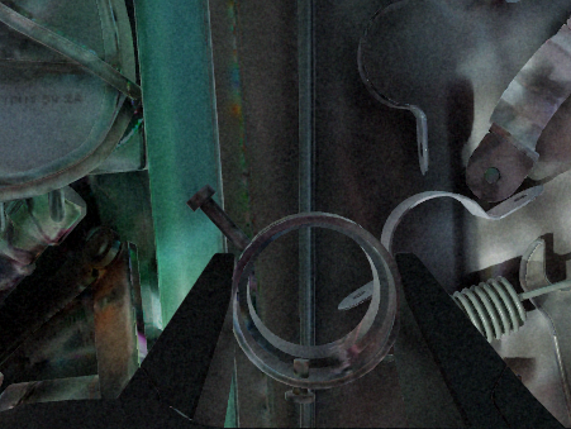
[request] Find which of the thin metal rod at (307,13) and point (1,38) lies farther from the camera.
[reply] the thin metal rod at (307,13)
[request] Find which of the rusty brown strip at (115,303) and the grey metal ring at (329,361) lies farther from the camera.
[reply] the rusty brown strip
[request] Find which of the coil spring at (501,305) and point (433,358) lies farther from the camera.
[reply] the coil spring at (501,305)
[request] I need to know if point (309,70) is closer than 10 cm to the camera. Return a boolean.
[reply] false
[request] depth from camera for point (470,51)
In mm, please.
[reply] roughly 242 mm
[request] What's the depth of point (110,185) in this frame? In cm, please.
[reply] roughly 23.9 cm
